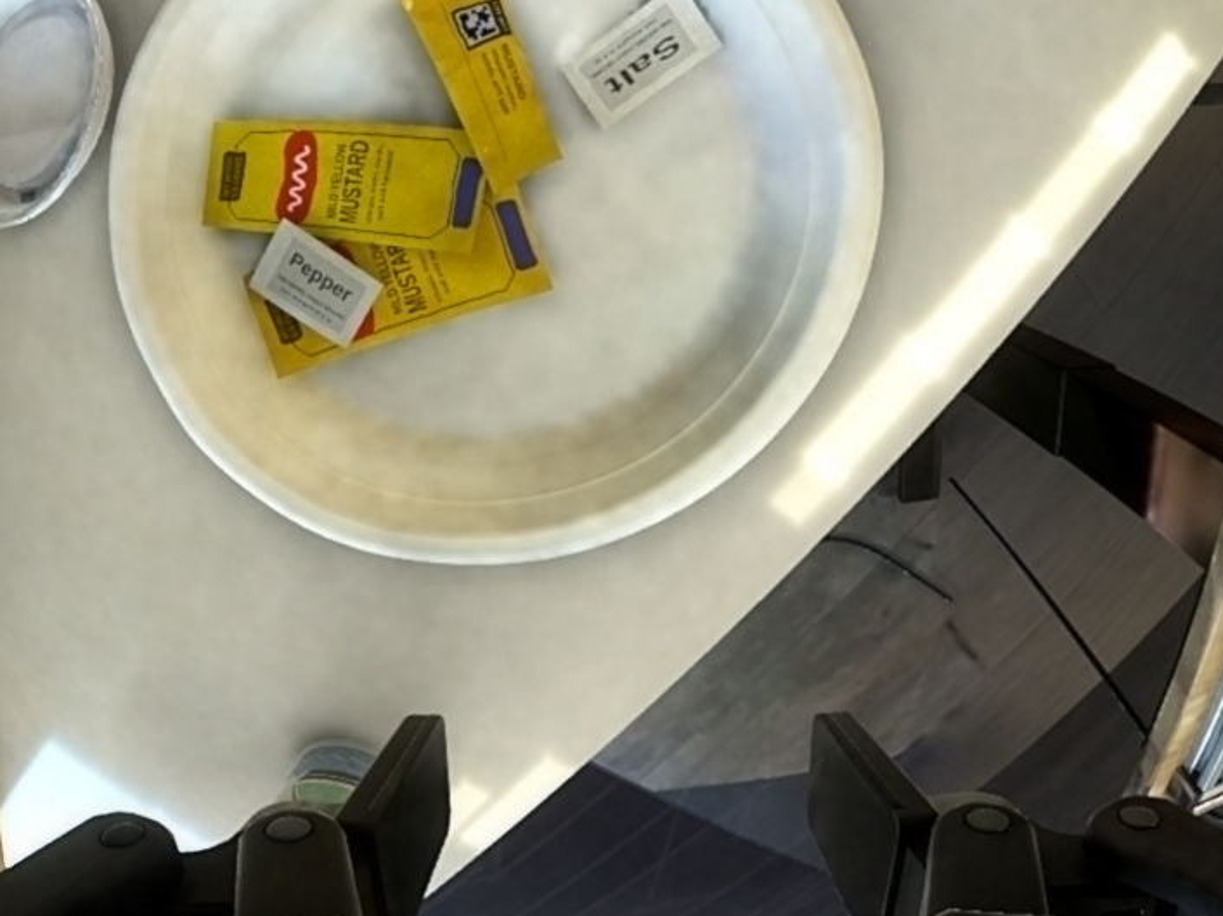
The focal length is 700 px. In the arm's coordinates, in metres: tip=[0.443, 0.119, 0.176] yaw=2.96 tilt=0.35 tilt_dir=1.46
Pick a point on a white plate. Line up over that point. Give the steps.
White plate: at (652, 409)
Spot straight below the gripper: (612, 503)
Gap right in the image: about 0.013 m
Gap up in the image: about 0.024 m
Image right, in the arm's axes = (cos(yaw), sin(yaw)) = (cos(2.96), sin(2.96)) = (-0.984, 0.181)
Image up, in the arm's axes = (-sin(yaw), cos(yaw)) = (-0.181, -0.984)
Move = gap right * image right + gap up * image up = 0.013 * (-0.984, 0.181) + 0.024 * (-0.181, -0.984) = (-0.017, -0.021) m
New position = tip + move = (0.443, 0.119) + (-0.017, -0.021) = (0.426, 0.098) m
Distance to move = sqrt((-0.017)^2 + (-0.021)^2) = 0.027 m
Lined up before the move (within 0.02 m)? 0.027 >= 0.02, so no
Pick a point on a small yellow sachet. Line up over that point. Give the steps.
Small yellow sachet: at (485, 64)
Spot straight below the gripper: (612, 503)
Gap right in the image: about -0.033 m
Gap up in the image: about 0.126 m
Image right, in the arm's axes = (cos(yaw), sin(yaw)) = (cos(2.96), sin(2.96)) = (-0.984, 0.181)
Image up, in the arm's axes = (-sin(yaw), cos(yaw)) = (-0.181, -0.984)
Move = gap right * image right + gap up * image up = -0.033 * (-0.984, 0.181) + 0.126 * (-0.181, -0.984) = (0.010, -0.130) m
New position = tip + move = (0.443, 0.119) + (0.010, -0.130) = (0.453, -0.011) m
Distance to move = sqrt(0.010^2 + (-0.130)^2) = 0.130 m
Lined up before the move (within 0.02 m)? 0.130 >= 0.02, so no
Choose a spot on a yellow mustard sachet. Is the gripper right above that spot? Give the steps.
Yellow mustard sachet: at (416, 205)
Spot straight below the gripper: (612, 503)
Gap right in the image: about -0.055 m
Gap up in the image: about 0.087 m
Image right, in the arm's axes = (cos(yaw), sin(yaw)) = (cos(2.96), sin(2.96)) = (-0.984, 0.181)
Image up, in the arm's axes = (-sin(yaw), cos(yaw)) = (-0.181, -0.984)
Move = gap right * image right + gap up * image up = -0.055 * (-0.984, 0.181) + 0.087 * (-0.181, -0.984) = (0.038, -0.096) m
New position = tip + move = (0.443, 0.119) + (0.038, -0.096) = (0.481, 0.023) m
Distance to move = sqrt(0.038^2 + (-0.096)^2) = 0.103 m
Lined up (within 0.02 m)? 0.103 >= 0.02, so no
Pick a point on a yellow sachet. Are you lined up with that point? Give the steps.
Yellow sachet: at (466, 281)
Spot straight below the gripper: (612, 503)
Gap right in the image: about -0.041 m
Gap up in the image: about 0.064 m
Image right, in the arm's axes = (cos(yaw), sin(yaw)) = (cos(2.96), sin(2.96)) = (-0.984, 0.181)
Image up, in the arm's axes = (-sin(yaw), cos(yaw)) = (-0.181, -0.984)
Move = gap right * image right + gap up * image up = -0.041 * (-0.984, 0.181) + 0.064 * (-0.181, -0.984) = (0.029, -0.070) m
New position = tip + move = (0.443, 0.119) + (0.029, -0.070) = (0.472, 0.049) m
Distance to move = sqrt(0.029^2 + (-0.070)^2) = 0.076 m
Lined up (within 0.02 m)? 0.076 >= 0.02, so no
